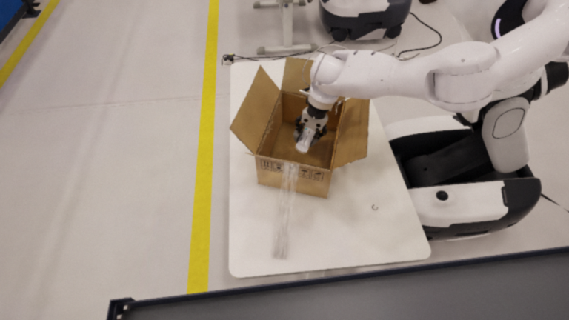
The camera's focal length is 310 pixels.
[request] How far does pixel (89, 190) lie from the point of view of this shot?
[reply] 1.79 m
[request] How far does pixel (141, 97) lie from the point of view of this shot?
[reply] 2.26 m
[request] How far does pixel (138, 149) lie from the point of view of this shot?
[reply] 1.97 m
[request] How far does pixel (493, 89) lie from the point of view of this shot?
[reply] 0.58 m
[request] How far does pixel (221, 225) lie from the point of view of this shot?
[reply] 1.65 m
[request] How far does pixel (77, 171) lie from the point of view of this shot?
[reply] 1.87 m
